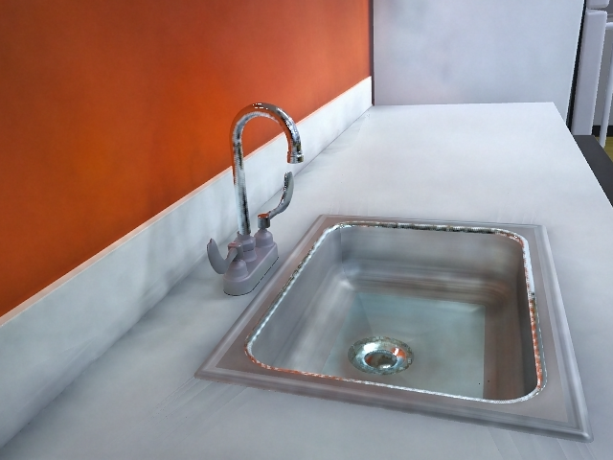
### The point at [441, 59] vs the faucet spout at [293, 132]: how much deeper into the scene is the first, in centimeters? Leave out the unit.
133.0

### When you look at this picture and think about how far things are from the camera, which would you say is nearer, the point at [272, 324] or the point at [322, 10]?
point at [272, 324]

### What is the depth separation between the faucet handle at [216, 264] and the point at [337, 285], the farther of the two, in centimeters? Leave out the unit.
31.1

### which is nearer, the point at [184, 163] or the point at [161, 384]
point at [161, 384]

### Give me the depth of the point at [557, 271]. Answer in centimeters. Leave out the unit.
73.2

### Checking: how far is the faucet handle at [216, 264] from the point at [557, 271], in centimeters? Leave out the unit.
44.7

